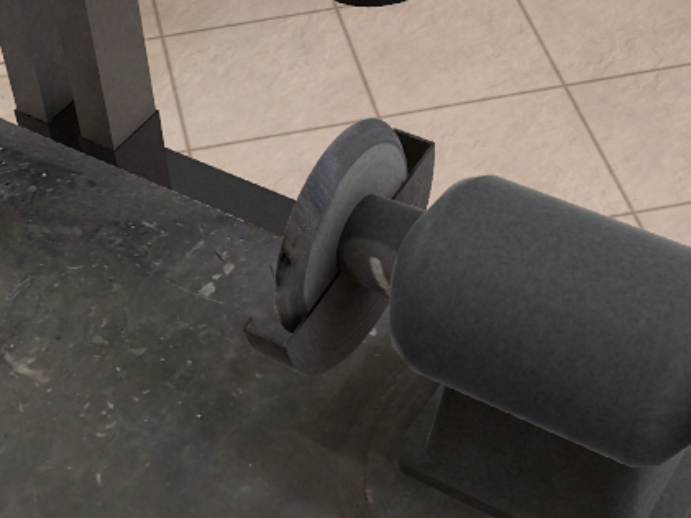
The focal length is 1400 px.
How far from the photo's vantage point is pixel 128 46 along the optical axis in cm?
146.0

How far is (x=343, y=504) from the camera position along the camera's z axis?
811 mm

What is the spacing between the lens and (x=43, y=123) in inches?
60.73

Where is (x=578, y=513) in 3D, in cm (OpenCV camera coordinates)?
(12.8, 14.1, 76.9)

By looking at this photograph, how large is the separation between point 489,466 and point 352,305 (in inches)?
4.70

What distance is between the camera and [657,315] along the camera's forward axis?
0.65 metres

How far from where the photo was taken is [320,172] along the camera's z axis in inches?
28.17

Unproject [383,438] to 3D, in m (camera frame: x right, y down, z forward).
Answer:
(0.023, 0.109, 0.844)

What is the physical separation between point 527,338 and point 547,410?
40 millimetres

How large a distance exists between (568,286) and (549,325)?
21mm

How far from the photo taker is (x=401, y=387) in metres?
0.87

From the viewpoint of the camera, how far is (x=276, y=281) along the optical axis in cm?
72.4

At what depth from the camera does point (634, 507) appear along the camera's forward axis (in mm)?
756

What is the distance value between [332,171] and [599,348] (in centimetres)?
16.5

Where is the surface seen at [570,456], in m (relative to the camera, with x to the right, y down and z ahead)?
(0.120, 0.106, 0.747)

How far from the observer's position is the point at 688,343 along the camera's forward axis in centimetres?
64.6
